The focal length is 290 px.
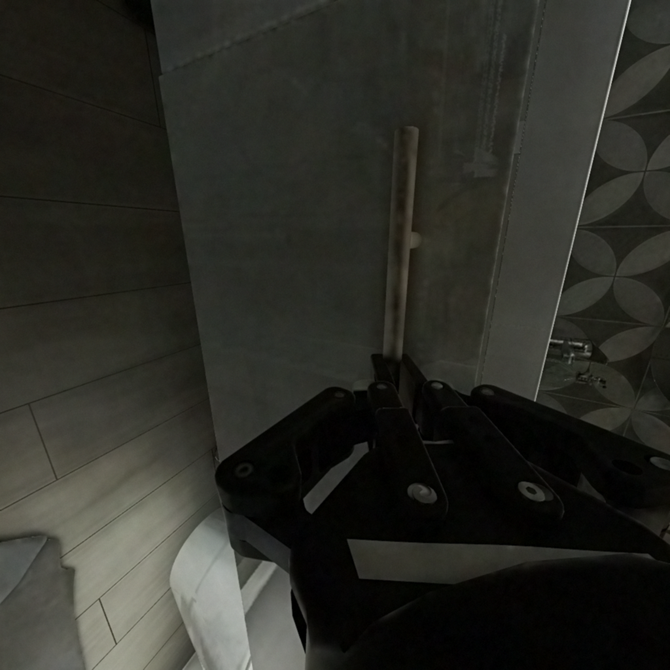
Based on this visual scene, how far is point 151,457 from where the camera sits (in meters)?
0.850

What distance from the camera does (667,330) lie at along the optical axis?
673 millimetres

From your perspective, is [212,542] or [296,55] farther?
[212,542]

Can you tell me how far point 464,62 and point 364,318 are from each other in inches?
5.12

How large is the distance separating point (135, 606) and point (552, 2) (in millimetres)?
1528

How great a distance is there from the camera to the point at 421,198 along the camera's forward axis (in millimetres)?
152

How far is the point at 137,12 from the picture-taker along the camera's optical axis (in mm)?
644

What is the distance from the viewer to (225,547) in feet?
3.112

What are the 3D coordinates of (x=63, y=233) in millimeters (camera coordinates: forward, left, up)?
(607, 566, 212)

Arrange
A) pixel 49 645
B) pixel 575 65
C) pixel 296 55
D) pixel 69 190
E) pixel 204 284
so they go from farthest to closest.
pixel 49 645, pixel 69 190, pixel 575 65, pixel 204 284, pixel 296 55

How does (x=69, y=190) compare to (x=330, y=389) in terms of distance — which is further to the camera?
(x=69, y=190)

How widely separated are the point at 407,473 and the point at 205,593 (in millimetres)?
1144

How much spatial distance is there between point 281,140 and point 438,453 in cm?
19.2

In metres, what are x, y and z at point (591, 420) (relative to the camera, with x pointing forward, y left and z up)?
(0.804, -0.707, -0.235)

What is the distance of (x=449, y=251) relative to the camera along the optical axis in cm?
15.2

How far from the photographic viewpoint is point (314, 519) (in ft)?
0.221

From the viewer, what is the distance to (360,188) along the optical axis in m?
0.165

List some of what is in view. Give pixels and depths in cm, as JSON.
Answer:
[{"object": "faucet handle", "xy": [578, 344], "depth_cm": 70.7}]
